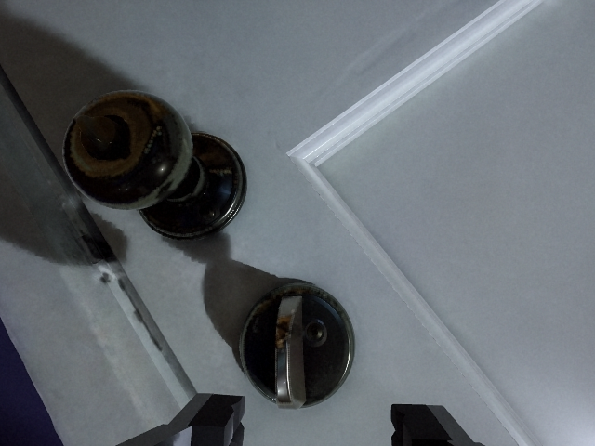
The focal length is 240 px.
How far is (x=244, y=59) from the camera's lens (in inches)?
6.65

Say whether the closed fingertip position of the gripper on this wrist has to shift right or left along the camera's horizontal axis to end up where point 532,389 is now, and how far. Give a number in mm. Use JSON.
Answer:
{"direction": "right", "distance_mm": 132}

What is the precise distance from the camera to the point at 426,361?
127 millimetres

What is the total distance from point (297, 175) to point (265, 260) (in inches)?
2.20

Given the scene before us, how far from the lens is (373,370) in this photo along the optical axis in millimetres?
129

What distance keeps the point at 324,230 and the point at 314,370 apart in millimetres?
74

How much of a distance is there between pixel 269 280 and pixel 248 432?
7.9 centimetres

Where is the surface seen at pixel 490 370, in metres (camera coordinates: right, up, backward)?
(0.116, -0.088, -0.138)

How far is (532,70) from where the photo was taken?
0.168 metres

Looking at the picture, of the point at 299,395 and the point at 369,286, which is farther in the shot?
the point at 369,286

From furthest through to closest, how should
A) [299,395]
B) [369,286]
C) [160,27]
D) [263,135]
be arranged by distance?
[160,27] → [263,135] → [369,286] → [299,395]

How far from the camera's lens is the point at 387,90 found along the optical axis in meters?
0.161

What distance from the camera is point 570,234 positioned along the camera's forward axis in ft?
0.483

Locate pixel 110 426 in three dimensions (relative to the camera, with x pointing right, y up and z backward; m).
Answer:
(-0.087, -0.095, -0.118)

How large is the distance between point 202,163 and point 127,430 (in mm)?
135

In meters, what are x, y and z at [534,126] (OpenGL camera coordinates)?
(0.167, 0.068, -0.161)

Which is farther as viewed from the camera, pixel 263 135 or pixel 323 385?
pixel 263 135

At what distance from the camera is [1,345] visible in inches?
5.83

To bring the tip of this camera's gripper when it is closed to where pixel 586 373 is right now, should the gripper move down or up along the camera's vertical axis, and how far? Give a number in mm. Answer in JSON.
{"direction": "down", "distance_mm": 27}

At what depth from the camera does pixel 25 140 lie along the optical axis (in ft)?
0.554

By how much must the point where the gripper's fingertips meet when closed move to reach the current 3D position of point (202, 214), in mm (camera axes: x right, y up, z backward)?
(-60, 67, -66)

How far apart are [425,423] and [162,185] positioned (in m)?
0.117

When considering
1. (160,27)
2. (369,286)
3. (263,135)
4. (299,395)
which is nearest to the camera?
(299,395)

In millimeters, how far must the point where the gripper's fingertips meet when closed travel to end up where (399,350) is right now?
74

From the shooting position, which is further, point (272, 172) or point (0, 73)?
point (0, 73)

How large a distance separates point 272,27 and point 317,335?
204 millimetres

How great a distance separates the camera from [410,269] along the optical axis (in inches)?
5.99
